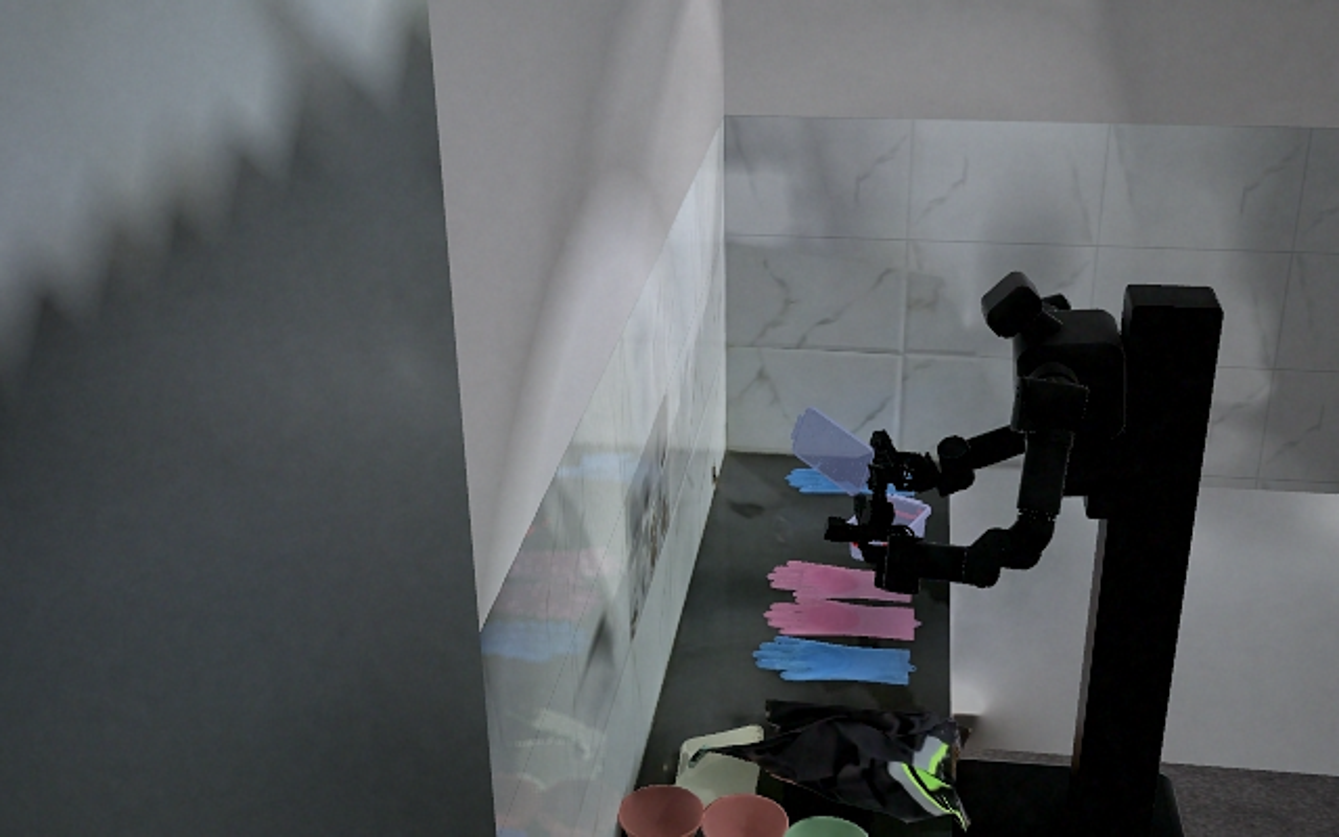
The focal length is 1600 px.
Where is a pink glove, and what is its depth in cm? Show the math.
Location: (821, 616)
Endpoints: (764, 615), (916, 620)
Size in pixels = √((916 - 764)² + (620 - 615)²) = 152 px
Real size ≈ 33.1 cm
Distance from the camera = focal length · real size / size in pixels = 1600 · 33.1 / 152 = 348.4 cm
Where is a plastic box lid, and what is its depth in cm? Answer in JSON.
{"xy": [844, 450], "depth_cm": 363.9}
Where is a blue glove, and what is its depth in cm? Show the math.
Location: (879, 662)
Endpoints: (751, 654), (908, 671)
Size in pixels = √((908 - 751)² + (671 - 654)²) = 158 px
Real size ≈ 32.9 cm
Distance from the camera = focal length · real size / size in pixels = 1600 · 32.9 / 158 = 333.2 cm
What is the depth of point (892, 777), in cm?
293.5
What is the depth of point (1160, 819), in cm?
391.5
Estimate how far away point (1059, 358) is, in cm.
323.2
